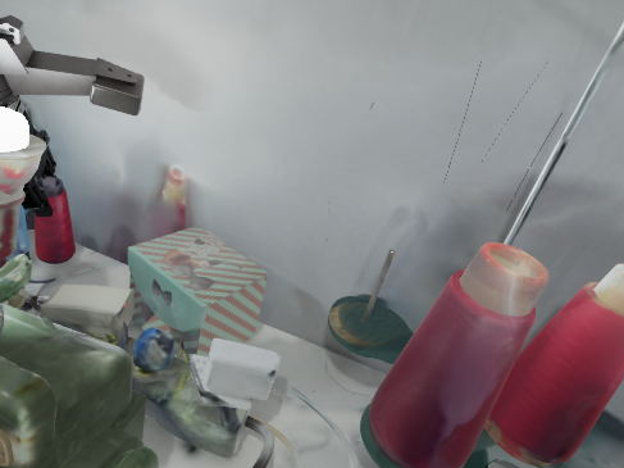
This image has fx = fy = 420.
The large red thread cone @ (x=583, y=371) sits 0.300 m from the camera.
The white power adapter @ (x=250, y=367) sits 0.365 m from the camera.
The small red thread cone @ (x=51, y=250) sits 0.549 m from the camera.
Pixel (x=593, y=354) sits 0.295 m from the camera.
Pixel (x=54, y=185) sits 0.531 m from the camera.
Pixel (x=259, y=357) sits 0.378 m from the camera.
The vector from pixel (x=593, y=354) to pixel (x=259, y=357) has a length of 0.262 m.
